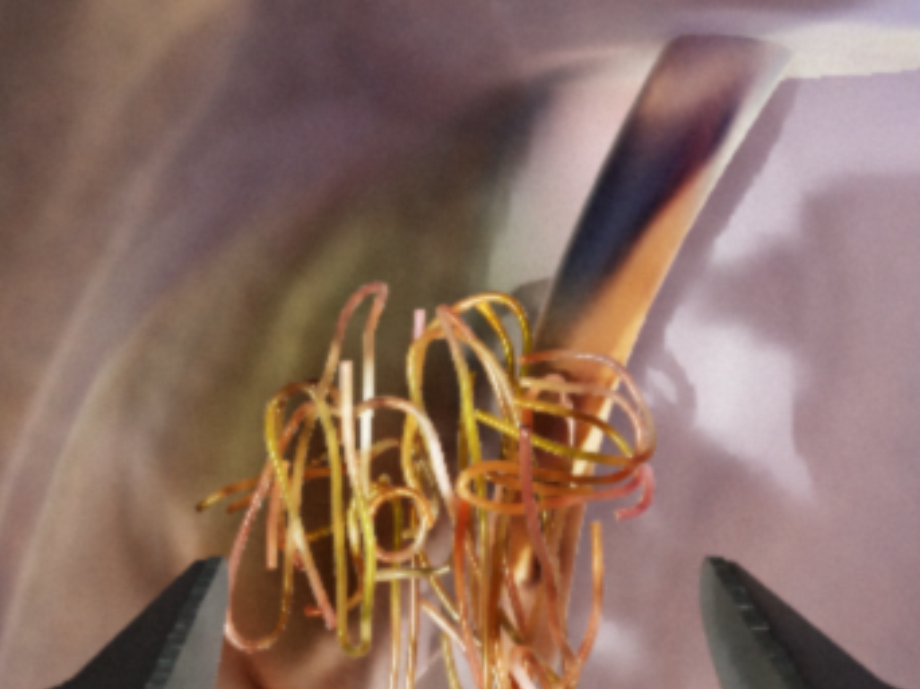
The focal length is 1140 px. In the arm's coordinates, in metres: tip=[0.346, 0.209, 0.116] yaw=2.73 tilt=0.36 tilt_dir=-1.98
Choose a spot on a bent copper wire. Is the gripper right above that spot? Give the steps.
Bent copper wire: at (646, 480)
Spot straight below the gripper: (447, 445)
Error right in the image ≈ 0.035 m
Error up in the image ≈ -0.001 m
Image right, in the arm's axes = (cos(yaw), sin(yaw)) = (cos(2.73), sin(2.73)) = (-0.916, 0.400)
Image up, in the arm's axes = (-sin(yaw), cos(yaw)) = (-0.400, -0.916)
Move = error right * image right + error up * image up = 0.035 * (-0.916, 0.400) + (-0.001) * (-0.400, -0.916) = (-0.032, 0.015) m
Goal = tip + move = (0.346, 0.209) + (-0.032, 0.015) = (0.314, 0.224) m
Distance to move = sqrt((-0.032)^2 + 0.015^2) = 0.035 m
Lined up (within 0.02 m)? 0.035 >= 0.02, so no
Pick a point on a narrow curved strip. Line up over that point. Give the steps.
Narrow curved strip: at (625, 195)
Spot straight below the gripper: (447, 445)
Error right in the image ≈ 0.029 m
Error up in the image ≈ 0.048 m
Image right, in the arm's axes = (cos(yaw), sin(yaw)) = (cos(2.73), sin(2.73)) = (-0.916, 0.400)
Image up, in the arm's axes = (-sin(yaw), cos(yaw)) = (-0.400, -0.916)
Move = error right * image right + error up * image up = 0.029 * (-0.916, 0.400) + 0.048 * (-0.400, -0.916) = (-0.046, -0.032) m
Goal = tip + move = (0.346, 0.209) + (-0.046, -0.032) = (0.300, 0.177) m
Distance to move = sqrt((-0.046)^2 + (-0.032)^2) = 0.056 m
Lined up before the move (within 0.02 m)? 0.056 >= 0.02, so no
